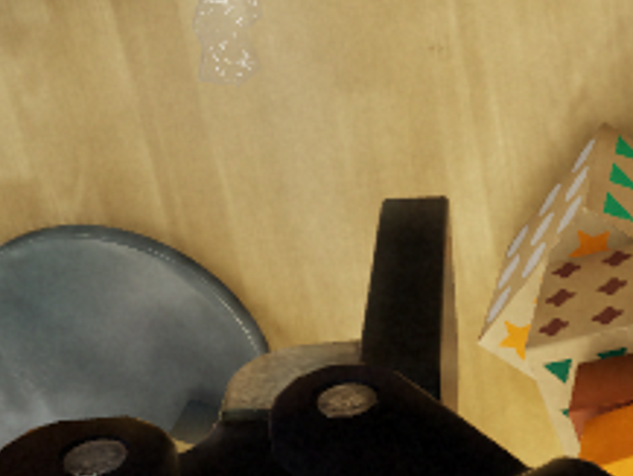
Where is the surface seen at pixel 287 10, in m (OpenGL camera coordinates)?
(-0.011, 0.086, -0.554)

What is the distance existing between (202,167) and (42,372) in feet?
0.418

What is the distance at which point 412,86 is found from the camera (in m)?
0.556

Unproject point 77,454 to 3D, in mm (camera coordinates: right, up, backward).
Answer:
(-17, -16, -113)

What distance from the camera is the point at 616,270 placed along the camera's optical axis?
0.473 meters

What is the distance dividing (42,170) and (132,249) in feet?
0.161

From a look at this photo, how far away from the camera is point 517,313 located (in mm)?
511

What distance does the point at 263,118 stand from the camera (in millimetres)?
580

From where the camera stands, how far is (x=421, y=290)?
0.138 m

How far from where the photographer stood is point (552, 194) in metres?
0.551

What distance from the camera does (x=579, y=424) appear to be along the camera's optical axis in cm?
43.0

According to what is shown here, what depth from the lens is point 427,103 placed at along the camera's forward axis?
0.558 m

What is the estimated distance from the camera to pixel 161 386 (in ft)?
2.121

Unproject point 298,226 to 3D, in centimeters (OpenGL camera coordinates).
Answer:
(-0.7, 0.5, -60.0)
